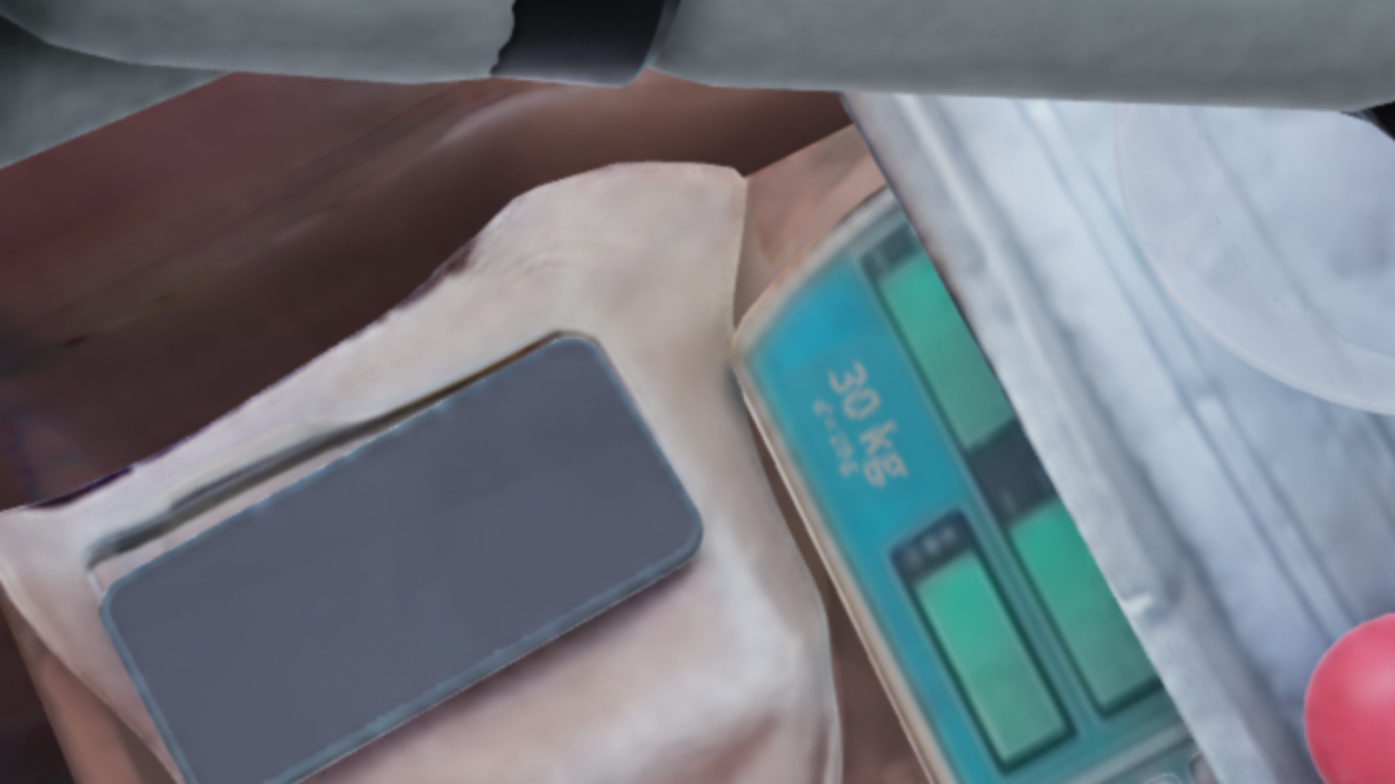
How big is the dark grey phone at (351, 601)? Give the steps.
True size ≈ 15.7 cm
Endpoints: (147, 713), (653, 437)
Apparent size = √((653 - 147)² + (713 - 437)²) = 576 px
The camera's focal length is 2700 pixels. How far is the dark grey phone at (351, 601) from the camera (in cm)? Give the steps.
Depth = focal length · true size / apparent size = 2700 · 15.7 / 576 = 73.6 cm
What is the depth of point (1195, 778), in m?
0.71
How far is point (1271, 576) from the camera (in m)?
0.68
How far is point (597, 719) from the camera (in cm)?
73.6
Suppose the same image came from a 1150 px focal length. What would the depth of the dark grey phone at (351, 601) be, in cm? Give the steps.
Depth = focal length · true size / apparent size = 1150 · 15.7 / 576 = 31.3 cm
